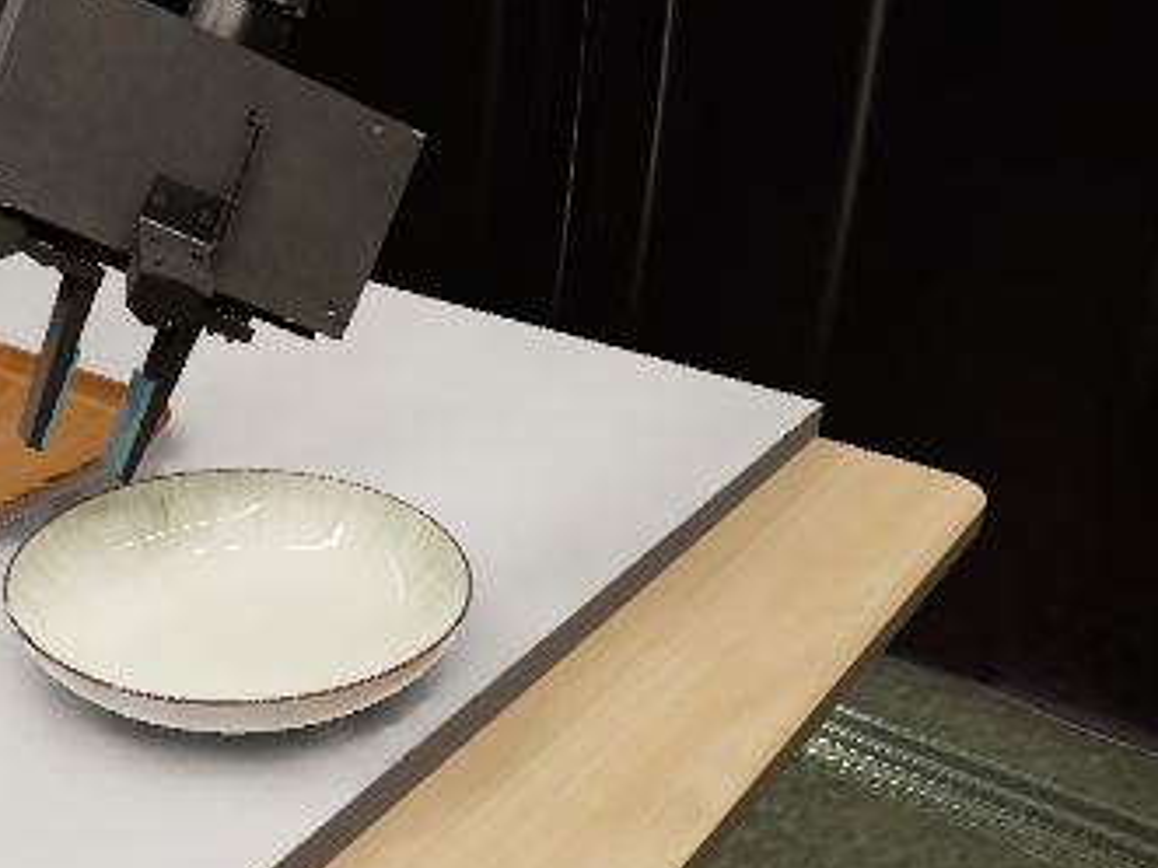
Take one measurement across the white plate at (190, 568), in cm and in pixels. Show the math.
Real size ≈ 18.1 cm
Edges: (4, 600), (472, 600)
Size in pixels = 472 - 4 = 468 px
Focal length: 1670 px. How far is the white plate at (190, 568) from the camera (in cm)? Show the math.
Distance = focal length × real size / size in pixels = 1670 × 18.1 / 468 = 64.6 cm
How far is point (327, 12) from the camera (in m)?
2.180
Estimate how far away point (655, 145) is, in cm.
194.9
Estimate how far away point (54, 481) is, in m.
0.749
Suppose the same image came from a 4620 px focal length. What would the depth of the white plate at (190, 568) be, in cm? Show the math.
Distance = focal length × real size / size in pixels = 4620 × 18.1 / 468 = 178.7 cm
